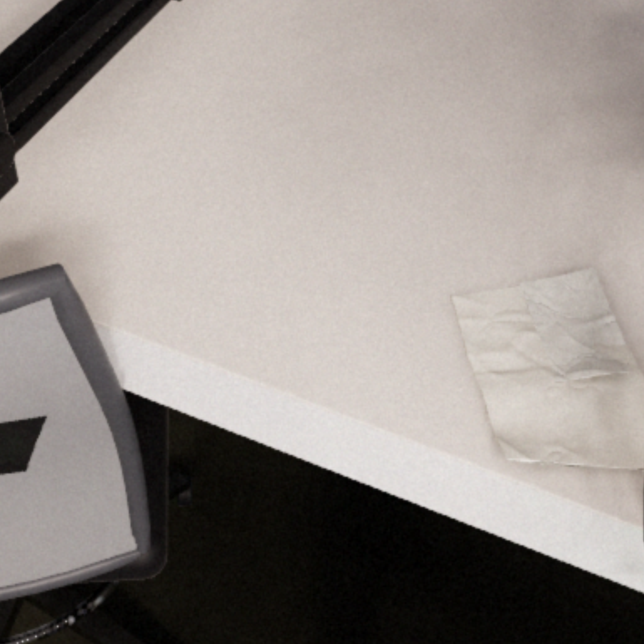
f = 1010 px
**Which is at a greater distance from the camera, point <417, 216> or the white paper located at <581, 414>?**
point <417, 216>

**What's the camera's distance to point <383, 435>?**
729 millimeters

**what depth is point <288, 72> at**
1012 millimeters

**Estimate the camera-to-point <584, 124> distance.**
987 millimeters

